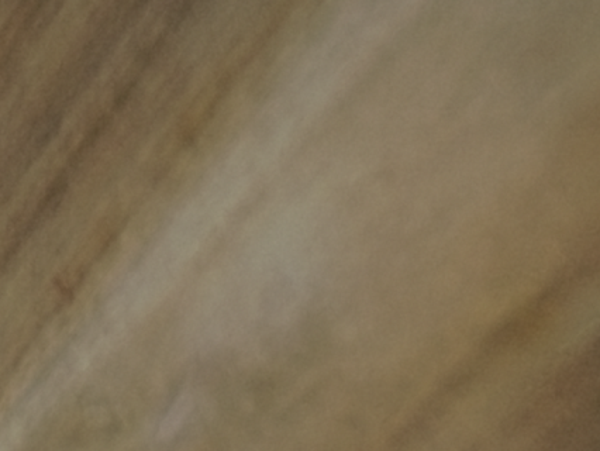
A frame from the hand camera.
(1) pixel 285,109 further from lens than pixel 509,58
Yes or no?
Solution: yes
(2) Please determine whether pixel 34,320 is closer to the camera than pixel 586,162. Yes or no?
Solution: no
(3) I need to know: is pixel 85,100 over 30 centimetres from the camera? Yes or no?
Solution: no
